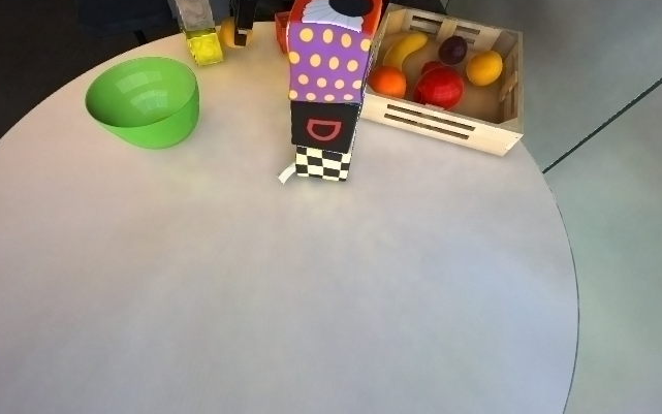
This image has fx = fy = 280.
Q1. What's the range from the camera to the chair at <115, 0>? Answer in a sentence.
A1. The distance from the camera to the chair at <115, 0> is 1398 mm.

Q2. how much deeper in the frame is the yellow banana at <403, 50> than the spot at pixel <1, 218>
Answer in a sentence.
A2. From the viewpoint, the yellow banana at <403, 50> is farther than the spot at pixel <1, 218> by approximately 185 mm.

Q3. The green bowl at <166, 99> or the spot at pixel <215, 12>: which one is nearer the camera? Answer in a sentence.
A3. Between the spot at pixel <215, 12> and the green bowl at <166, 99>, the nearer to the camera turns out to be the green bowl at <166, 99>.

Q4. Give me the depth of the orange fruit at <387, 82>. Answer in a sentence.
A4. The distance between the lens and the orange fruit at <387, 82> is 468 mm.

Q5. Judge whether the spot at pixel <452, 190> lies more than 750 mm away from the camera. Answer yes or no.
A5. no

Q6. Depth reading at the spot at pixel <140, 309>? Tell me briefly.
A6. The spot at pixel <140, 309> sits 337 mm from the camera.

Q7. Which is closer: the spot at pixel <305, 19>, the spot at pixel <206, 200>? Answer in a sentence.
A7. Between the spot at pixel <305, 19> and the spot at pixel <206, 200>, the one more in the foreground is the spot at pixel <305, 19>.

